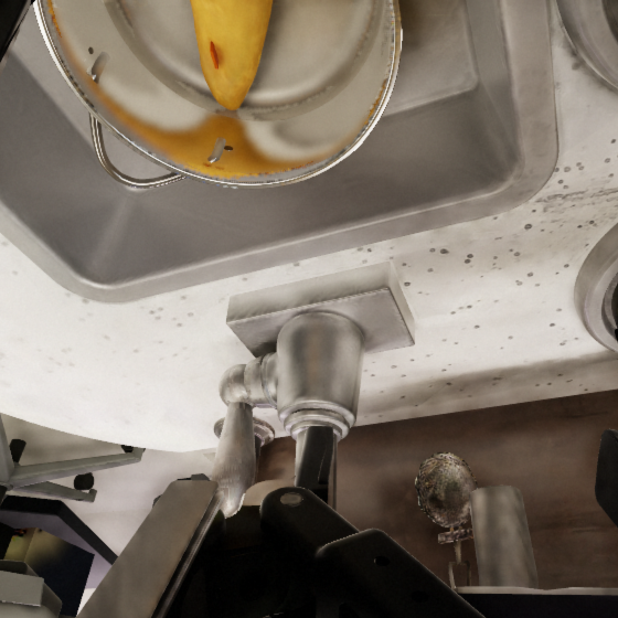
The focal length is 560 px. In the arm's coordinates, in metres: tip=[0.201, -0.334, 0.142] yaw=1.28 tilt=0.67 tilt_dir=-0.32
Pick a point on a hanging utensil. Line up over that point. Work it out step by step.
Hanging utensil: at (440, 489)
Where the gripper would land: (423, 101)
Error right in the picture ≈ 0.020 m
Error up in the picture ≈ -0.154 m
Picture right, in the arm's axes = (cos(yaw), sin(yaw)) = (cos(1.28), sin(1.28)) = (0.287, 0.958)
Picture up, in the arm's axes = (-sin(yaw), cos(yaw)) = (-0.958, 0.287)
Move = error right × picture right + error up × picture up = 0.020 × (0.287, 0.958) + (-0.154) × (-0.958, 0.287) = (0.153, -0.025) m
Target = tip + move = (0.201, -0.334) + (0.153, -0.025) = (0.354, -0.359) m
Distance to move = √(0.153² + (-0.025)²) = 0.155 m
Lined up before moving (within 0.02 m)? 0.155 ≥ 0.02, so no
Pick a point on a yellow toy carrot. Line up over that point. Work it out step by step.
Yellow toy carrot: at (238, 45)
Where the gripper would land: (423, 101)
Error right in the picture ≈ -0.083 m
Error up in the picture ≈ 0.040 m
Picture right, in the arm's axes = (cos(yaw), sin(yaw)) = (cos(1.28), sin(1.28)) = (0.287, 0.958)
Picture up, in the arm's axes = (-sin(yaw), cos(yaw)) = (-0.958, 0.287)
Move = error right × picture right + error up × picture up = -0.083 × (0.287, 0.958) + 0.040 × (-0.958, 0.287) = (-0.062, -0.068) m
Target = tip + move = (0.201, -0.334) + (-0.062, -0.068) = (0.139, -0.402) m
Distance to move = √((-0.062)² + (-0.068)²) = 0.092 m
Lined up before moving (within 0.02 m)? 0.092 ≥ 0.02, so no
